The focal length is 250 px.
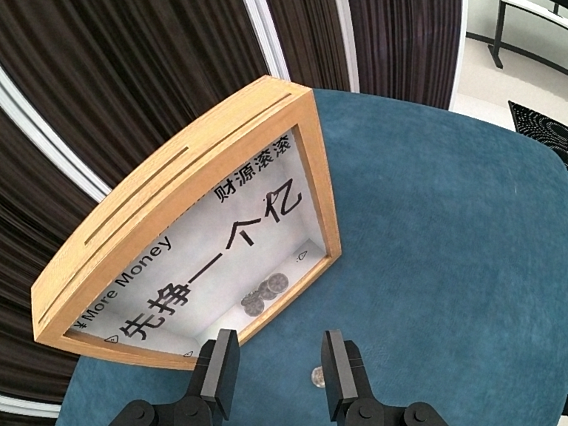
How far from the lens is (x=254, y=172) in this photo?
14.0cm

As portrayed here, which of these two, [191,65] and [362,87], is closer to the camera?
[191,65]

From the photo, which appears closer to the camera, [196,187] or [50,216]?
[196,187]

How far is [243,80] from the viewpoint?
521 mm

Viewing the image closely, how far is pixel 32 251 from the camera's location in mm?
275

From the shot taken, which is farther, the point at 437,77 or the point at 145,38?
the point at 437,77

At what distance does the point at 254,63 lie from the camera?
0.510m

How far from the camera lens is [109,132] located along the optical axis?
0.380 m

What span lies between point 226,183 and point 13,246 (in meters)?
0.443

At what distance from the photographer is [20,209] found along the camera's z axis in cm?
25.3

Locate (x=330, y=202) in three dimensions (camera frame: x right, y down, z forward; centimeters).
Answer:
(3.8, -0.9, 20.4)

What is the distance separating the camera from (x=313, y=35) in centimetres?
61.5

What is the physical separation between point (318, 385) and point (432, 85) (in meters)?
1.222

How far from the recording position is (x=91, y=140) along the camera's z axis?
1.181ft

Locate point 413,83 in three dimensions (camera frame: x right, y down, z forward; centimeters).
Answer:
(59.3, -59.3, 92.4)

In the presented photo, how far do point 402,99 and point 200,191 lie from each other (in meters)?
1.210

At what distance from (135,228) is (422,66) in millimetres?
1192
